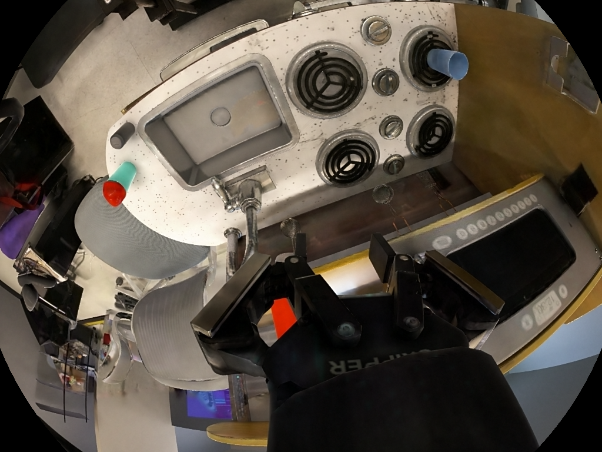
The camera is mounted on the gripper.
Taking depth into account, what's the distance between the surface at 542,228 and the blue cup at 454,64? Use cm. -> About 28.3 cm
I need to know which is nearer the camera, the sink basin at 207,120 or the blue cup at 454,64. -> The blue cup
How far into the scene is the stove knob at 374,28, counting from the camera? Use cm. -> About 22.9 cm
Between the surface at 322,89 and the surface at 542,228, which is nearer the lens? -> The surface at 542,228
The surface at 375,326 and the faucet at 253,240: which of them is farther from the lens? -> The faucet at 253,240
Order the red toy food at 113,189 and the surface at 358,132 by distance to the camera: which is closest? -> The red toy food at 113,189
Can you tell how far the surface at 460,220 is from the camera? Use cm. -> About 21.6 cm
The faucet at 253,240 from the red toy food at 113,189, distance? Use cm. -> About 25.7 cm
